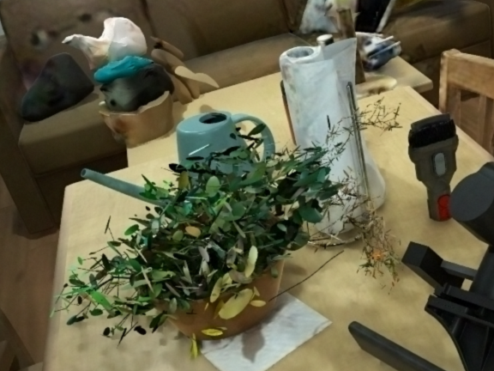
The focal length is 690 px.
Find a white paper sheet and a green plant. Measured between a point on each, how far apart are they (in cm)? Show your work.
White paper sheet: at (276, 337), depth: about 87.6 cm
Green plant: at (208, 264), depth: about 89.3 cm
Offset across the image: about 12.7 cm
Depth offset = 89.3 - 87.6 = 1.7 cm
Total distance = sqrt(offset across the image^2 + depth offset^2) = sqrt(12.7^2 + 1.7^2) = 12.8 cm
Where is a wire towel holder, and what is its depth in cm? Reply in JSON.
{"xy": [367, 193], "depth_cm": 103.2}
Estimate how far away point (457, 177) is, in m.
1.13
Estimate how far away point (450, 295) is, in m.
0.71
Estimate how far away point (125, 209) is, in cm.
125.4
